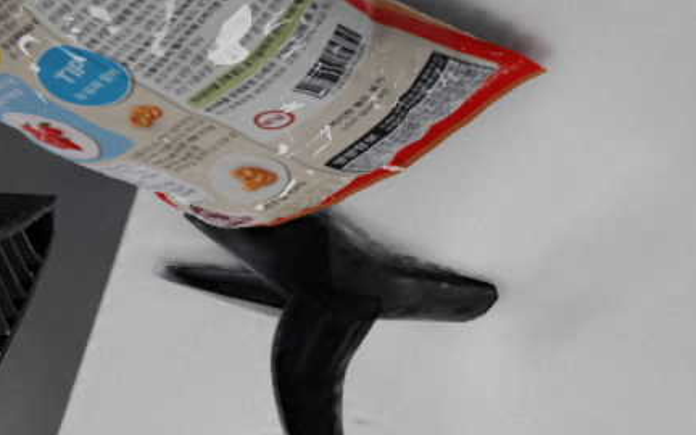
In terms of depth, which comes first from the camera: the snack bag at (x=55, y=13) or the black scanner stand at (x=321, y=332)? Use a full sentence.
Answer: Looking at the snack bag at (x=55, y=13) and the black scanner stand at (x=321, y=332), what sits nearer the lens is the snack bag.
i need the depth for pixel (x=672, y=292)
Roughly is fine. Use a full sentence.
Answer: From where the picture was taken, pixel (x=672, y=292) is about 0.53 m away.
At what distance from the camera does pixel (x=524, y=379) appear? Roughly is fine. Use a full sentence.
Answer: The camera is separated from pixel (x=524, y=379) by 0.64 m.
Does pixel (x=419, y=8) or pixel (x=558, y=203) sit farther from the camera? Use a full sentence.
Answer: Checking pixel (x=419, y=8) against pixel (x=558, y=203), the farther from the camera turns out to be pixel (x=558, y=203).
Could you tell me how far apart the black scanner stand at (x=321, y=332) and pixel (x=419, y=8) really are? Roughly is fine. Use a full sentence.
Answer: The black scanner stand at (x=321, y=332) and pixel (x=419, y=8) are 0.20 m apart.
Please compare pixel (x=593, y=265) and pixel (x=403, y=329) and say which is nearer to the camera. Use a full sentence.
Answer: Comparing how far pixel (x=593, y=265) and pixel (x=403, y=329) are from the camera, the nearer is pixel (x=593, y=265).
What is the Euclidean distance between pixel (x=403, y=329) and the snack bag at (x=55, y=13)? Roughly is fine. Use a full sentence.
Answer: Going straight from pixel (x=403, y=329) to the snack bag at (x=55, y=13) covers 0.35 m.
